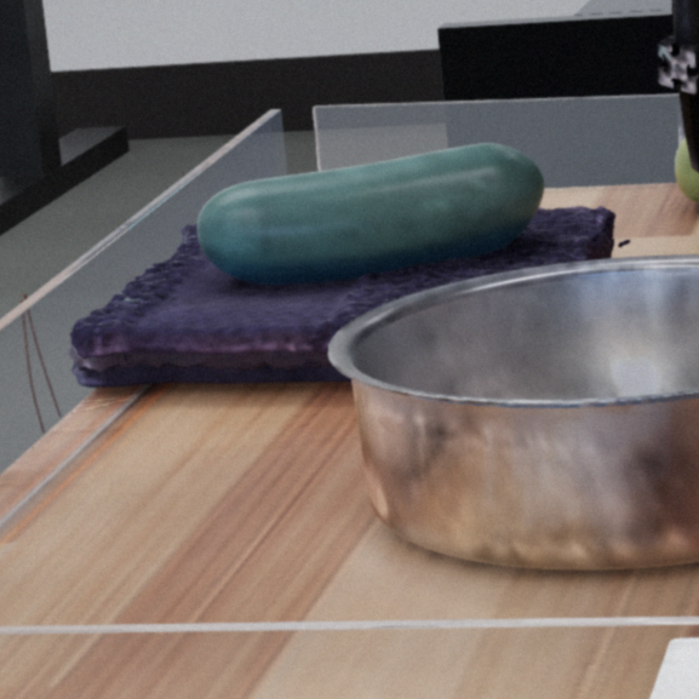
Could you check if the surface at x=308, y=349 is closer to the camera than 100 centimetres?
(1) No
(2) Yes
2
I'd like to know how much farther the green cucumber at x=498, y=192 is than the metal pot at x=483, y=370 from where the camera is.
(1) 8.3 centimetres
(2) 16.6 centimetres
1
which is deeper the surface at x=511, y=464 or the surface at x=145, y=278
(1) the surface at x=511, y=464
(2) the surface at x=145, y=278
2
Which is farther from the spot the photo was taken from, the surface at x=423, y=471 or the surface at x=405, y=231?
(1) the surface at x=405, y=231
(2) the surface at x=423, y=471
1
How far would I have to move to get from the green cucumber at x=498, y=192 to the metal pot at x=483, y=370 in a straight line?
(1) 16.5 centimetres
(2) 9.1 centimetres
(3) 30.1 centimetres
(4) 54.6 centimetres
2
